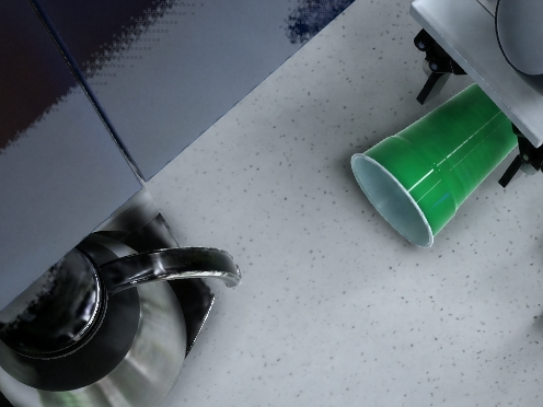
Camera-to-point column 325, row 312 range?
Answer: Around 5.3 ft
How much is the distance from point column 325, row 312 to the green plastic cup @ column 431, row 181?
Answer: Around 0.5 ft
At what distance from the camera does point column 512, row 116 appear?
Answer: Around 4.6 ft
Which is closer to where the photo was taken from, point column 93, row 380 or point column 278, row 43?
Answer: Point column 278, row 43
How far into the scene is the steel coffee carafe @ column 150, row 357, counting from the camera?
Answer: Around 4.9 ft
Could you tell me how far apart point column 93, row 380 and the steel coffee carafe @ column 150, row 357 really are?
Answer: Around 0.2 ft
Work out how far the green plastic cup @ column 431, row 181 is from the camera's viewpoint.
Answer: Around 5.1 ft
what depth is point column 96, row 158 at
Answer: Around 3.2 ft
